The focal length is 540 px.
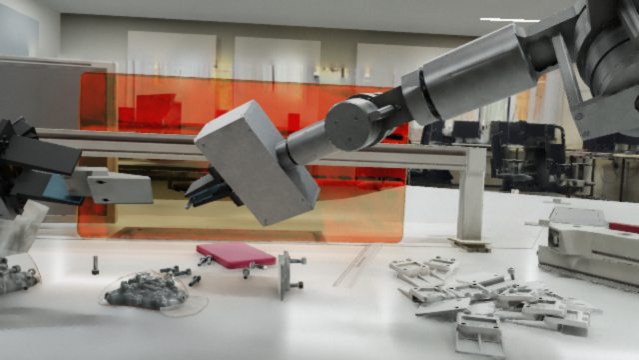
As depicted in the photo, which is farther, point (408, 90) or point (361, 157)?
point (361, 157)

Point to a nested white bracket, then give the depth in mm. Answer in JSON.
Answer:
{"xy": [580, 319], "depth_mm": 592}

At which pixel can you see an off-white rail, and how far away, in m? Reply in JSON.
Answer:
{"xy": [610, 239], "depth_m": 0.787}

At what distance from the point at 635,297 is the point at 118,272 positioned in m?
0.719

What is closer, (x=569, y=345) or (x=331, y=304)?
(x=569, y=345)

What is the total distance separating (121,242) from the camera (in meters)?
0.972

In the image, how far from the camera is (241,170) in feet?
2.231

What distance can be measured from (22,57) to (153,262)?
506mm

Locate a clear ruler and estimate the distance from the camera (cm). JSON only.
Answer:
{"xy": [363, 258], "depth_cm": 90.7}

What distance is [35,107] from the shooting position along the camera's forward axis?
1041mm

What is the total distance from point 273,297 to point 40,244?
0.489 m

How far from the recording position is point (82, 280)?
28.47 inches

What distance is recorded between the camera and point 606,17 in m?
0.399

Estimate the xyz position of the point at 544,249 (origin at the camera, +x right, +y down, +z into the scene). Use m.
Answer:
(0.364, 0.112, 0.879)

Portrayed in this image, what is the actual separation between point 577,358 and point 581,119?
263mm

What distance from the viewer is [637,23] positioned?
0.359 m

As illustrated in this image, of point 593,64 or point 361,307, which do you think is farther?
point 361,307

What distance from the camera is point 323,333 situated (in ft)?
1.850

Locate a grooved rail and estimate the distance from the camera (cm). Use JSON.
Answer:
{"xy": [559, 264], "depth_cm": 85.8}

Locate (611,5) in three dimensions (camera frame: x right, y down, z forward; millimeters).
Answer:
(211, -126, 393)

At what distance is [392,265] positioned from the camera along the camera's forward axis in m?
0.808

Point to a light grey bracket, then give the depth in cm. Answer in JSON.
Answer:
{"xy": [472, 335], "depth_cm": 55.8}
